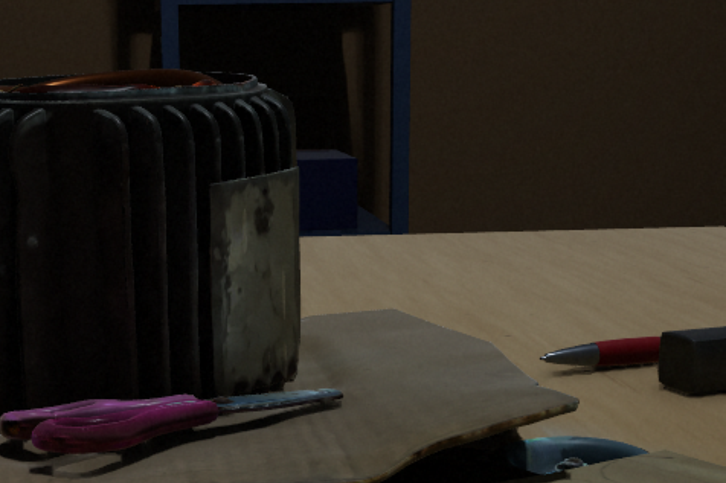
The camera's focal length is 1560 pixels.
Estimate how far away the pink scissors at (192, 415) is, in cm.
58.8
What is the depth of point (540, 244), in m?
1.129
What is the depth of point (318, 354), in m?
0.700
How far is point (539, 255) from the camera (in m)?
1.075
